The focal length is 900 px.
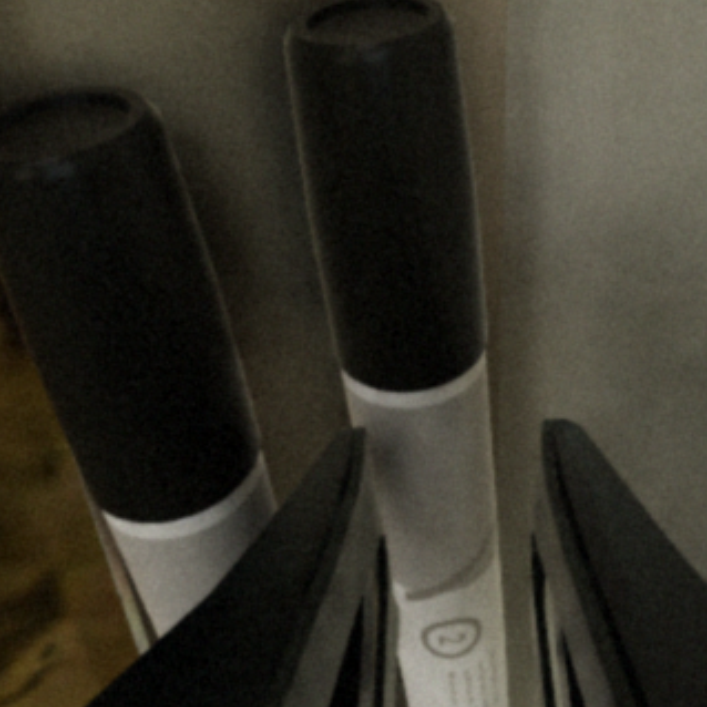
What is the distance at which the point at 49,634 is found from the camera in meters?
1.22

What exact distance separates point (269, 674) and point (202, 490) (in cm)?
3.2

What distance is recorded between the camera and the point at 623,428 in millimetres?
106

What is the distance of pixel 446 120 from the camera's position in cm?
8.2

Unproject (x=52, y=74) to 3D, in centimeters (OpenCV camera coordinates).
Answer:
(-2.6, -2.5, 8.1)

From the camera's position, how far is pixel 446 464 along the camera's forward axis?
107 millimetres

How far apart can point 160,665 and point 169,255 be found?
3.2cm

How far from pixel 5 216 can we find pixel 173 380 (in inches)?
0.78

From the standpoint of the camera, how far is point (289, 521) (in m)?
0.08

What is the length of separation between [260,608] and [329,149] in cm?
4.0

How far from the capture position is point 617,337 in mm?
101

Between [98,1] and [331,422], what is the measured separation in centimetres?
5.9

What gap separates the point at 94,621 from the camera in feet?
4.09

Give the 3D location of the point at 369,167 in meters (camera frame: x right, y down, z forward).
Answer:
(0.002, -0.017, 0.082)

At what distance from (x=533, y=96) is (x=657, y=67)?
21 millimetres

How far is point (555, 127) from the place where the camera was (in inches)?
3.85

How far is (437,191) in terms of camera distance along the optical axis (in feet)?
0.28

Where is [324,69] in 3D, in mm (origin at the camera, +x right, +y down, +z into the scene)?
(-2, -25, 78)
